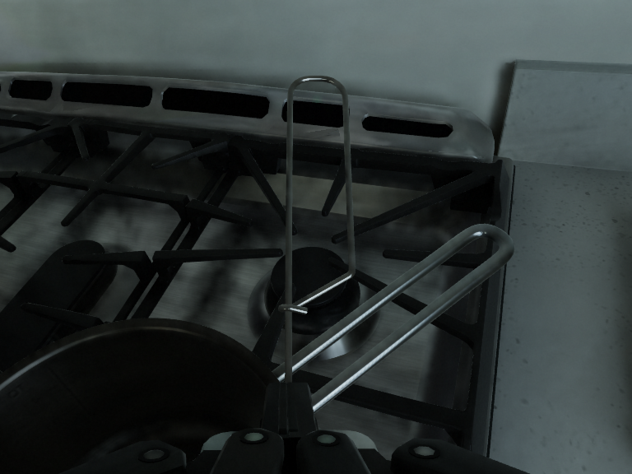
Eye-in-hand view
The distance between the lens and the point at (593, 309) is 41.2 cm.
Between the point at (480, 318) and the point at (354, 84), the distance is 31.2 cm.
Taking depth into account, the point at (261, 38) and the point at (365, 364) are 43.7 cm apart.
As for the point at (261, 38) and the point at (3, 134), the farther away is the point at (3, 134).
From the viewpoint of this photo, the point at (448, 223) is 51.8 cm away.
